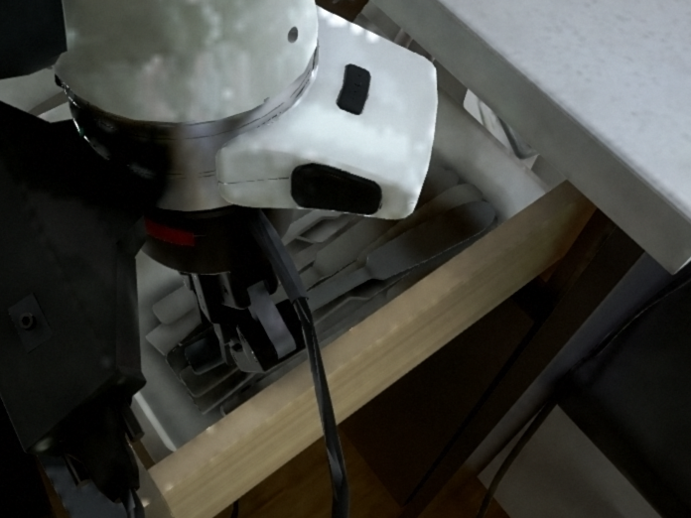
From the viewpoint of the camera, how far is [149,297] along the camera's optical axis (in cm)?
45.6

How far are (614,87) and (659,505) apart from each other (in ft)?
1.55

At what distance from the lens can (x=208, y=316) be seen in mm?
357

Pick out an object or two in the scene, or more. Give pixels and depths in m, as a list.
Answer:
- table knife [173, 306]: 0.445 m

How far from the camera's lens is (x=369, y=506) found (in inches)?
45.05

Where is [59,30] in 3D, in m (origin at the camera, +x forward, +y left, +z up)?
(0.183, 0.073, 0.058)

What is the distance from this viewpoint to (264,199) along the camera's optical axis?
251 millimetres

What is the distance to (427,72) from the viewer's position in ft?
0.88

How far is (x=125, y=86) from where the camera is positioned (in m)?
0.21

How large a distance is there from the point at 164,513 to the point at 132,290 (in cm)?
14.1

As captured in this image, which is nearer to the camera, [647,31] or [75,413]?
[75,413]

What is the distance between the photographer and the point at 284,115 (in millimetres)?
234

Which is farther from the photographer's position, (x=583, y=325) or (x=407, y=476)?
(x=407, y=476)

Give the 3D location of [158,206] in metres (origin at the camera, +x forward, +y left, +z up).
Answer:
(0.253, 0.064, 0.018)

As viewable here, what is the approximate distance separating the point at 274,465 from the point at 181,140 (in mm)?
247

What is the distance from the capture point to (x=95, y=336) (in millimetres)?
224

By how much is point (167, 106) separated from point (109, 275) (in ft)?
0.20

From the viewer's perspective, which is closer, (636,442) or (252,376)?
(252,376)
